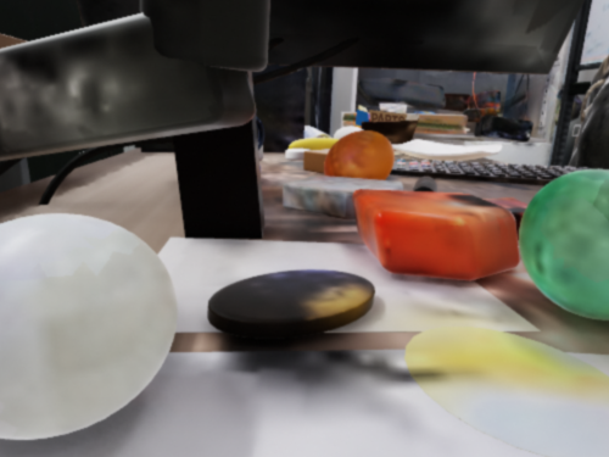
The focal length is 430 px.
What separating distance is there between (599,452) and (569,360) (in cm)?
5.1

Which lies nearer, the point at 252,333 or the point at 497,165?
the point at 252,333

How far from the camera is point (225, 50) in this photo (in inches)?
5.74

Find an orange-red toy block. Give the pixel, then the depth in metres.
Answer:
(445, 237), 0.236 metres

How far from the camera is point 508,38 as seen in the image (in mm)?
543

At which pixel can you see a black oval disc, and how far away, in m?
(336, 307), 0.191 m

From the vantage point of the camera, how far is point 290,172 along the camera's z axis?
64.9 cm

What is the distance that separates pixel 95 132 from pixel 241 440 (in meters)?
0.12

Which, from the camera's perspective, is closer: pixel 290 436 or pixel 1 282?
pixel 1 282

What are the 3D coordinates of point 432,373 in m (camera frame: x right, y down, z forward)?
(0.047, 0.053, 0.158)

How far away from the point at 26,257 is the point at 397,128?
1291mm

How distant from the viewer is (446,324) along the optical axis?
0.641 ft

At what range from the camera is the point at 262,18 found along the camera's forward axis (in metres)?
0.15

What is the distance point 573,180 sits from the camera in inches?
7.36

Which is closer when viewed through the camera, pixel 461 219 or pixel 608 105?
pixel 461 219

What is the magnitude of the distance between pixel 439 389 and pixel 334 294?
6.8 centimetres

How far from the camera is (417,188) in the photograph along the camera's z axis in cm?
39.7

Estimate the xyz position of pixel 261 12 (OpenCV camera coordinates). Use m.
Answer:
(-0.015, -0.076, 0.153)

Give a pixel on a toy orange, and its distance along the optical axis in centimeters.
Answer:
(364, 160), 44.4 centimeters

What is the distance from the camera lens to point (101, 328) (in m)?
0.11
